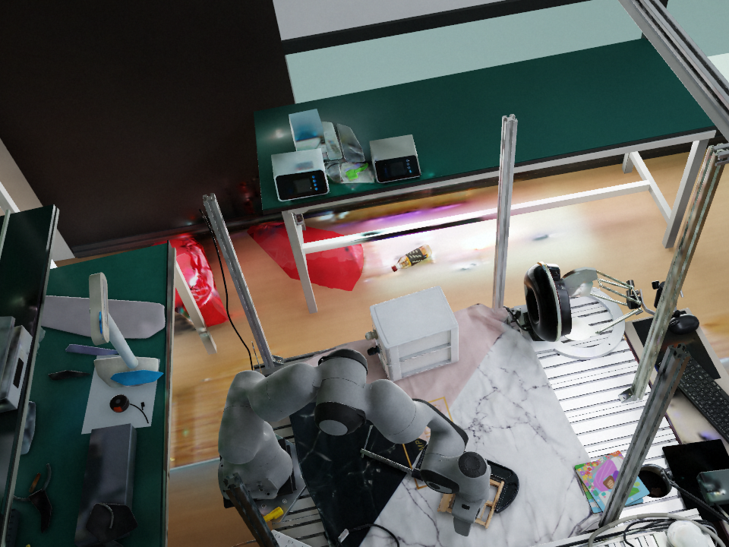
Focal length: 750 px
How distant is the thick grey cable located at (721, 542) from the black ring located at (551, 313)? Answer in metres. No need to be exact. around 0.7 metres
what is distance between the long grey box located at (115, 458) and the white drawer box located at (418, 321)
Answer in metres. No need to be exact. around 1.0 metres
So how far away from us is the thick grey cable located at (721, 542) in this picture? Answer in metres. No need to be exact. around 2.0 metres
